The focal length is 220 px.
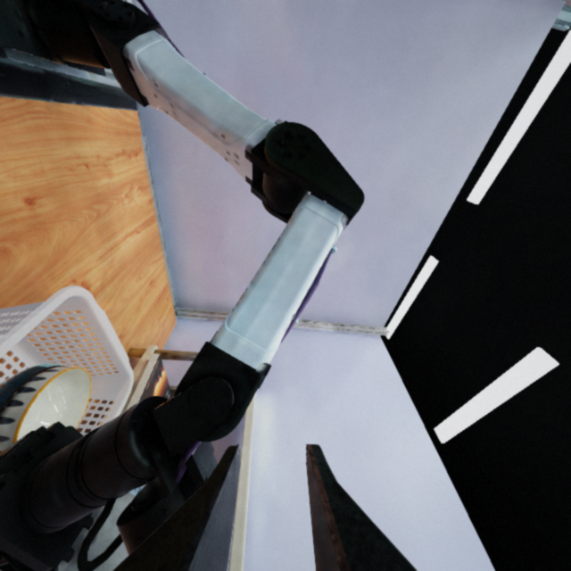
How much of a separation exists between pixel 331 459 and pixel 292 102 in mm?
979

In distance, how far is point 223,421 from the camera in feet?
0.559

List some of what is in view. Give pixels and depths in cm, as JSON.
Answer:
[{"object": "white plastic bin", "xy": [87, 304], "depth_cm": 29.4}, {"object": "bowl", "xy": [7, 392], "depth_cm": 24.6}]

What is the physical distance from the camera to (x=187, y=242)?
0.789 metres

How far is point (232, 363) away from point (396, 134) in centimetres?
73.8

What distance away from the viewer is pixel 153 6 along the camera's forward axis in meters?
0.474

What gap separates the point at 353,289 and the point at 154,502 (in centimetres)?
86.6

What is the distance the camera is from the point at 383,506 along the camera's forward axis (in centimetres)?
56.6

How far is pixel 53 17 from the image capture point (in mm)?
258

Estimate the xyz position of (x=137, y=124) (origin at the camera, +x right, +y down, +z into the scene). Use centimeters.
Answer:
(-35.4, -38.6, 53.0)

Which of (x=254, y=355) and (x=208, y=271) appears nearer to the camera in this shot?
(x=254, y=355)

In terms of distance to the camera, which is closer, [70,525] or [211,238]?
[70,525]

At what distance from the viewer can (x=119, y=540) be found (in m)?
0.161

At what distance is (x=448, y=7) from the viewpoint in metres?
0.482

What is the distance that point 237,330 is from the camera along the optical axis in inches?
7.49

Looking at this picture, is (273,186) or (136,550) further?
(273,186)

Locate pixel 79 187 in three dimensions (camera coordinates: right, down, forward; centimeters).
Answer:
(-35.9, -17.1, 38.6)

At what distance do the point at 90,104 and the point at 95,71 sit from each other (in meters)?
0.064
